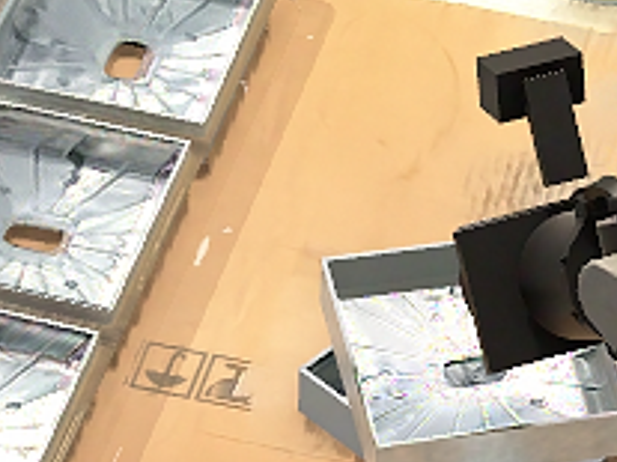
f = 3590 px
The distance between the lens and the point at (546, 305) is 5 ft.
Of the point at (570, 81) and the point at (73, 236), nearest the camera position is the point at (570, 81).
The point at (78, 84) lies at roughly 6 ft from the camera.
The distance from the camera to the point at (204, 108) is 6 ft.
The point at (192, 70) sits 6 ft from the camera.
From where the picture was taken, the point at (153, 105) is about 6 ft away.
